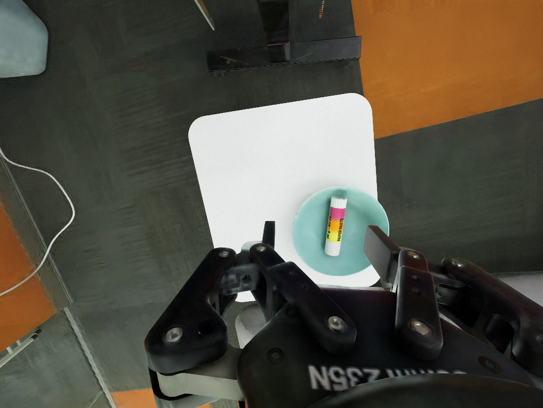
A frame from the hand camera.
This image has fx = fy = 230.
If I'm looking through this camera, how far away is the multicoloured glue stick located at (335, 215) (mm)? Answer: Somewhere near 428 millimeters.
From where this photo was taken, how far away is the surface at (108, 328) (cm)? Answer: 139.2 centimeters.
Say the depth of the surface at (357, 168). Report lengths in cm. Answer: Depth: 44.1 centimeters.
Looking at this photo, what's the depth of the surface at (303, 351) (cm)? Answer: It's 6.7 centimeters away.
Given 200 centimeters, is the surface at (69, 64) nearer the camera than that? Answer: Yes.
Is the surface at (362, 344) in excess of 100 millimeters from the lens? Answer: No.
